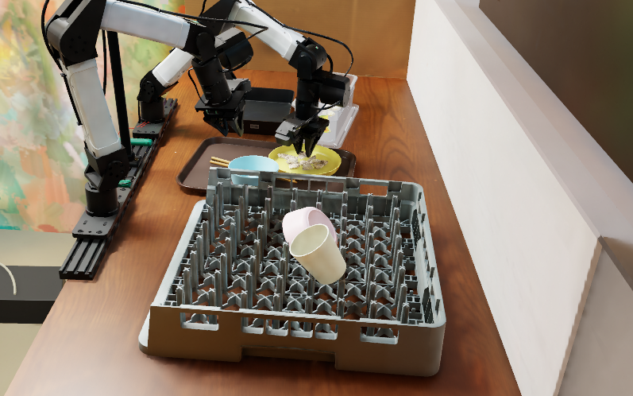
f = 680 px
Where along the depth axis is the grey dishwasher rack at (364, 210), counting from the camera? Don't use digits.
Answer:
One hundred fifty-one centimetres.
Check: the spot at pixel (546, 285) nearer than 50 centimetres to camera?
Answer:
No.
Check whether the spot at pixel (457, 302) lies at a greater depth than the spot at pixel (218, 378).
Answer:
Yes.
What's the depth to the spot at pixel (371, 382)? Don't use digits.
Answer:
One hundred seven centimetres.
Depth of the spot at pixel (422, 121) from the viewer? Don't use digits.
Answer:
Two hundred five centimetres.
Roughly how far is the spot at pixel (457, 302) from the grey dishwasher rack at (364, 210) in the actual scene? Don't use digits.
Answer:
Thirty-three centimetres.
